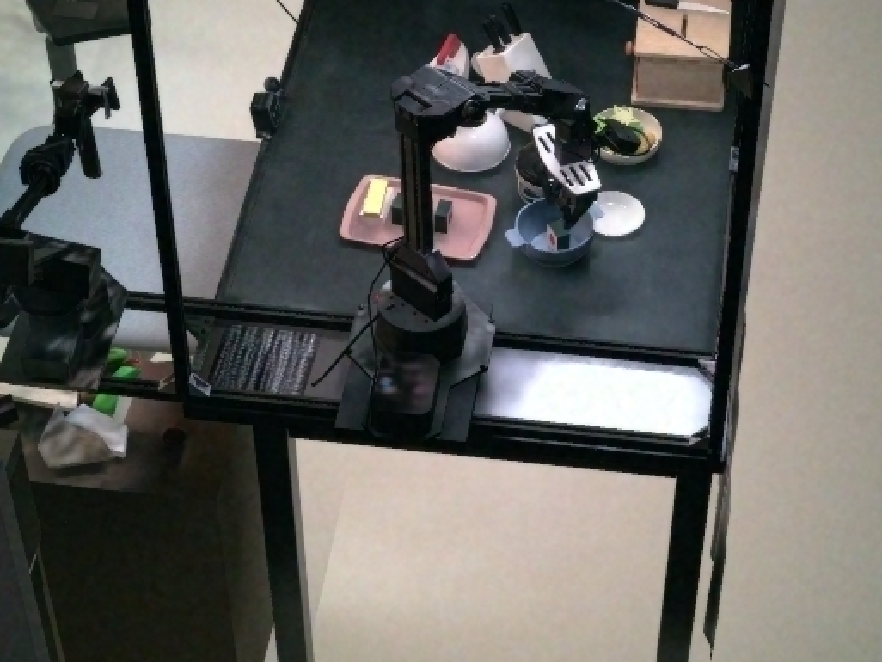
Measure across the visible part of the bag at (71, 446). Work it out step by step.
Real size ≈ 7.6 cm
Edge pixels: (53, 469), (85, 430)
Apparent size = √((85 − 53)² + (469 − 430)²) = 50 px
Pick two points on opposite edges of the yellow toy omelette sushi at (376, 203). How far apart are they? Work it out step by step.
Real size ≈ 7.8 cm
Edge pixels: (369, 226), (385, 180)
Apparent size = √((385 − 369)² + (226 − 180)²) = 49 px
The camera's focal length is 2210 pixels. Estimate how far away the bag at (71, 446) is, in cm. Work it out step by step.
Distance = focal length × real size / apparent size = 2210 × 7.6 / 50 = 335.9 cm
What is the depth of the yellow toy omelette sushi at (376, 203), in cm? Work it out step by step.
Distance = focal length × real size / apparent size = 2210 × 7.8 / 49 = 351.8 cm
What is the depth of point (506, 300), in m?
3.26
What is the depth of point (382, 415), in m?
3.00
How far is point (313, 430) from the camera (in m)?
3.12
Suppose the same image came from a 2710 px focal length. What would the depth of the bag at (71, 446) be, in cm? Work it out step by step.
Distance = focal length × real size / apparent size = 2710 × 7.6 / 50 = 411.9 cm
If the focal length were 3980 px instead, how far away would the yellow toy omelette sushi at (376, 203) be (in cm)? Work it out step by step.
Distance = focal length × real size / apparent size = 3980 × 7.8 / 49 = 633.6 cm
